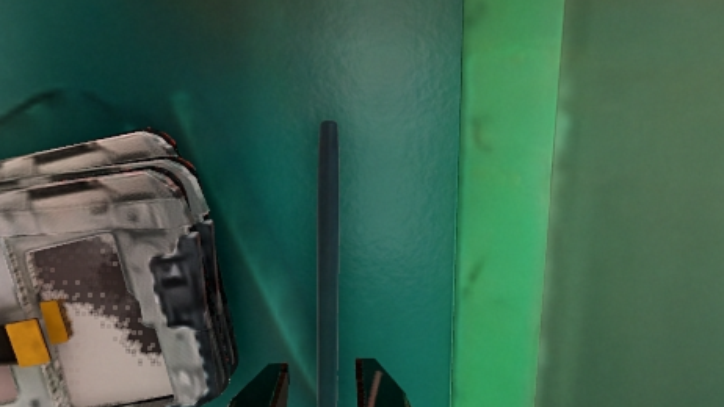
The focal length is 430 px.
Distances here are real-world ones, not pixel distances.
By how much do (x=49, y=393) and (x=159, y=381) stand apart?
30mm

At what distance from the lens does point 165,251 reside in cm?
11.6

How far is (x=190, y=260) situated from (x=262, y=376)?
40 mm

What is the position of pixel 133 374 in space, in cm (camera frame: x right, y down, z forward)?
(-6.7, 5.0, 12.4)

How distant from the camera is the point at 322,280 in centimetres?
13.4

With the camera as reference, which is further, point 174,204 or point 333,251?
point 333,251

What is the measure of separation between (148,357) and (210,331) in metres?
0.020

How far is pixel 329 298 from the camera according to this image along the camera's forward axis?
135mm

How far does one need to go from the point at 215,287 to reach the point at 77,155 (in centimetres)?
5.3

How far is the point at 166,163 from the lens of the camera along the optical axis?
0.114 meters

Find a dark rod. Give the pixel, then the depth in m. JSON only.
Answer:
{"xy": [329, 345], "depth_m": 0.139}

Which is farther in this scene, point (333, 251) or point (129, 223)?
point (333, 251)

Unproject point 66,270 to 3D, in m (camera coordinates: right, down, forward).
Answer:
(-0.081, 0.018, 0.115)

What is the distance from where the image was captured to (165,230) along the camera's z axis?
115 mm

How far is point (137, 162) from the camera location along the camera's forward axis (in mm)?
117

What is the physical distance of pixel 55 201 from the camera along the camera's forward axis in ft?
0.352

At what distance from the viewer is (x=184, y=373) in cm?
12.5
